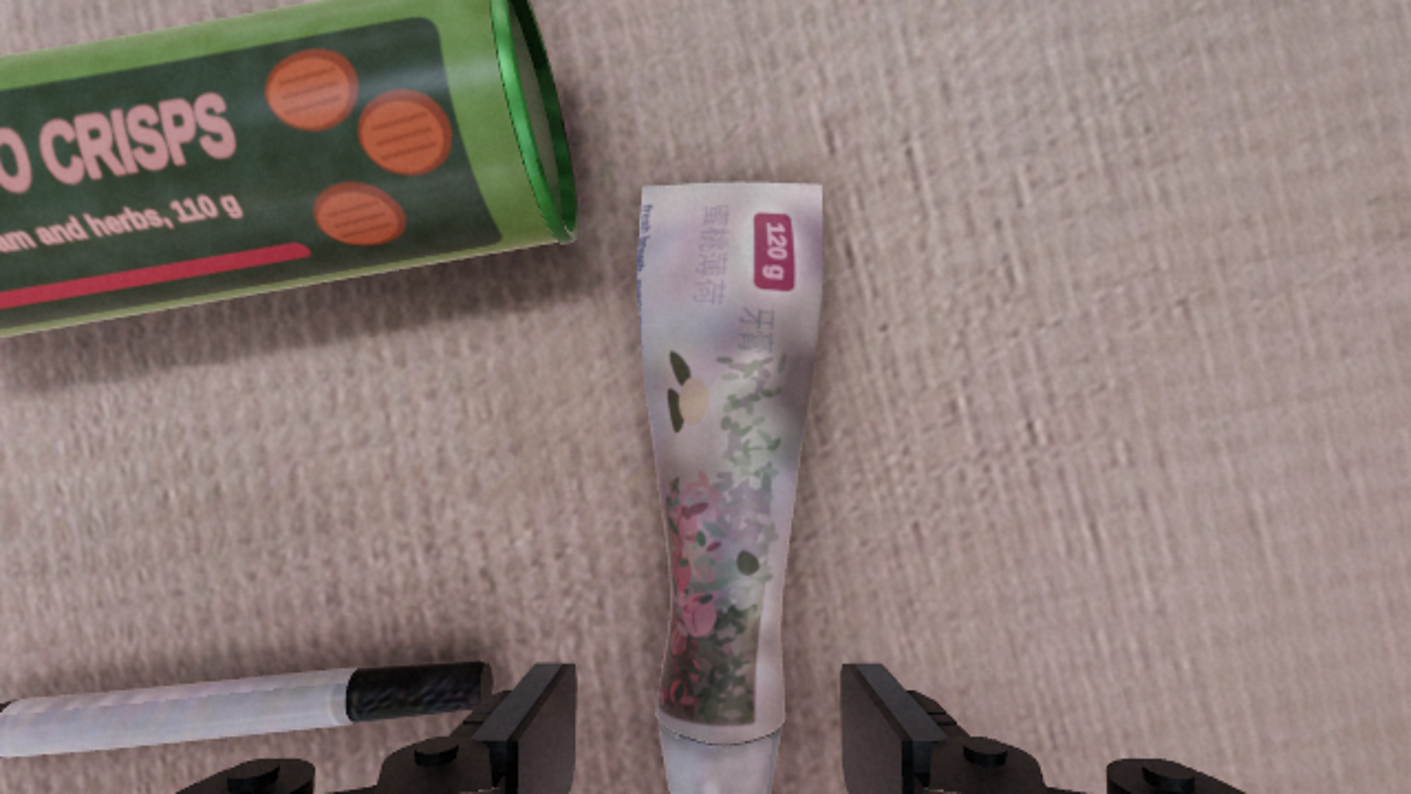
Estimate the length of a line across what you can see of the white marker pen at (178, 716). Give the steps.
True size ~ 1.5 cm
Endpoints: (175, 686), (181, 740)
Size in the image = sqrt((181 - 175)**2 + (740 - 686)**2) = 54 px
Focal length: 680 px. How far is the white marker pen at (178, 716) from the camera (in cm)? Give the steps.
Depth = focal length * true size / size in the image = 680 * 1.5 / 54 = 18.9 cm
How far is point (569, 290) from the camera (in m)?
0.210
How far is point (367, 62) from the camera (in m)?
0.144
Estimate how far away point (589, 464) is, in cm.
20.8
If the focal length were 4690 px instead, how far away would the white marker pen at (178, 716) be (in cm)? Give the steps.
Depth = focal length * true size / size in the image = 4690 * 1.5 / 54 = 130.3 cm
